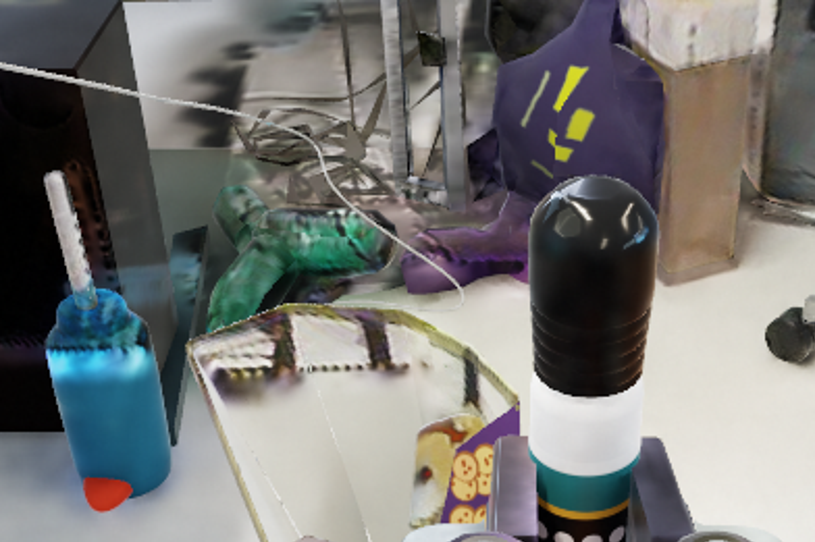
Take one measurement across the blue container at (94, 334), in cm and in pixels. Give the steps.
True size ~ 11.7 cm
Opposite edges: (45, 344), (147, 324)
Apparent size = sqrt((147 - 45)**2 + (344 - 324)**2) = 104 px
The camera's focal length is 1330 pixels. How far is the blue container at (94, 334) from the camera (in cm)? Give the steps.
Distance from the camera = focal length * true size / apparent size = 1330 * 11.7 / 104 = 149.6 cm
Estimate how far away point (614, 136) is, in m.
1.989
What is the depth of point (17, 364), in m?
1.704
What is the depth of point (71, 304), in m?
1.548
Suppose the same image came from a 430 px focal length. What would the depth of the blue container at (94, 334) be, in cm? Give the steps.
Distance from the camera = focal length * true size / apparent size = 430 * 11.7 / 104 = 48.4 cm
